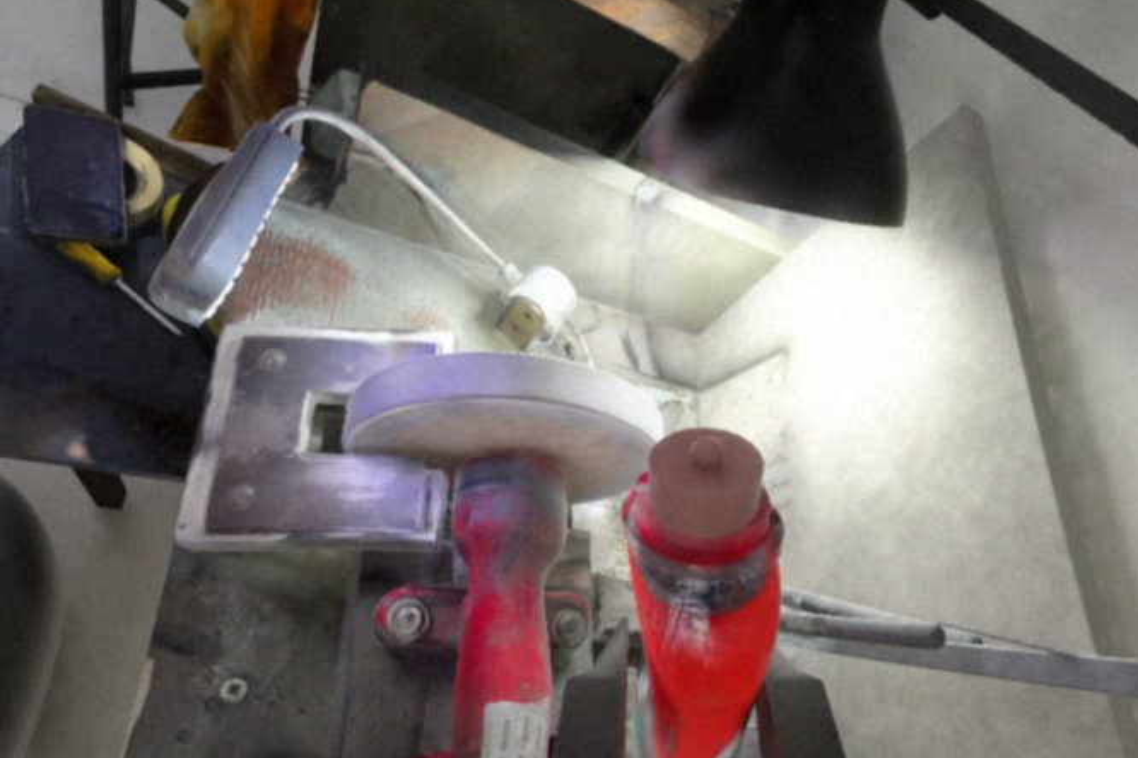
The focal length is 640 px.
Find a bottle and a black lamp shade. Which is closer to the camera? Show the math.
Bottle: at (708, 528), depth ≈ 11.8 cm
Black lamp shade: at (788, 103), depth ≈ 23.6 cm
Compare the depths: 11.8 < 23.6
Answer: bottle
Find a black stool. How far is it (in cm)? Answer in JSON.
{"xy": [118, 64], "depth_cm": 87.4}
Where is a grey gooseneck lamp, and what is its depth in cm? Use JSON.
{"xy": [205, 251], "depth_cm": 19.1}
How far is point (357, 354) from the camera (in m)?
0.291
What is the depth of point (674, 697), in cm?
12.8
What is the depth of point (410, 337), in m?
0.300
